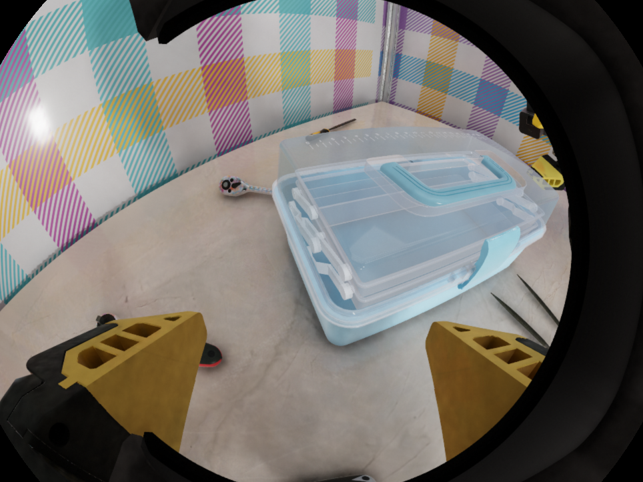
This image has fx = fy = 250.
Hey, which is nearer the camera, the wrench located at (229, 186) or the blue storage box located at (393, 224)?
A) the blue storage box B) the wrench

A

I wonder if the point at (258, 374) is further away from the camera than the point at (471, 123).
A) Yes B) No

B

I'm trying to figure out if the point at (403, 25) or the point at (219, 77) is closer to the camera. Which?
A) the point at (219, 77) B) the point at (403, 25)

A

Guess how far the point at (309, 100) is from the lens.
A) 54.8 cm B) 34.7 cm

A

Does the point at (174, 304) fall at a range of less than 13 cm from the camera?
A) Yes B) No

B

Need depth of the point at (281, 445) from the camera.
A) 14.0 cm B) 27.9 cm C) 19.7 cm

A

How far is the wrench located at (229, 186) away from the blue storage box located at (393, 224)?
A) 15.5 cm B) 25.8 cm

B

